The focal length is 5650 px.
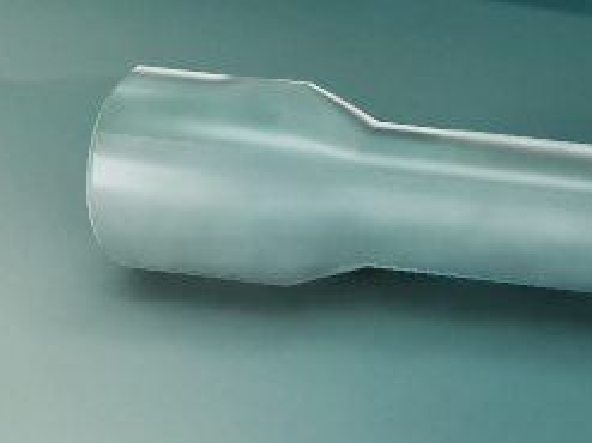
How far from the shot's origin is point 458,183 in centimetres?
59.2

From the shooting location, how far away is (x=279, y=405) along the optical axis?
586 mm

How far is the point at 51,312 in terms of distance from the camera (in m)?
0.61

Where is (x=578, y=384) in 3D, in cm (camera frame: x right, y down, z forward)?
(2.9, 1.7, 58.4)

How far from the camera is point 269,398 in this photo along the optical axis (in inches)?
23.13

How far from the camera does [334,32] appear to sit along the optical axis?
2.198 ft

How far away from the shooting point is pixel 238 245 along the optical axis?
0.60 metres

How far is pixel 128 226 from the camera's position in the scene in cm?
60.4

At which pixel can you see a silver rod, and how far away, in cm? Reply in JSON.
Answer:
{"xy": [310, 166], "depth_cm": 59.6}

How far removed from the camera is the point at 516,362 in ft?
1.94
